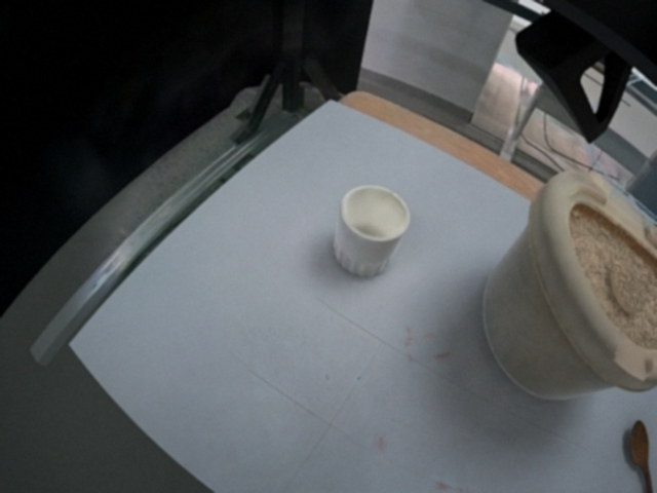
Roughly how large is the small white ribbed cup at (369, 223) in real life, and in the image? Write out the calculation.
True span ≈ 8.7 cm
Endpoints: (347, 268), (387, 189)
Apparent span = √((387 - 347)² + (268 - 189)²) = 89 px
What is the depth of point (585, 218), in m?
0.22
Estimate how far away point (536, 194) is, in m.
0.23
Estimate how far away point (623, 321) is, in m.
0.17
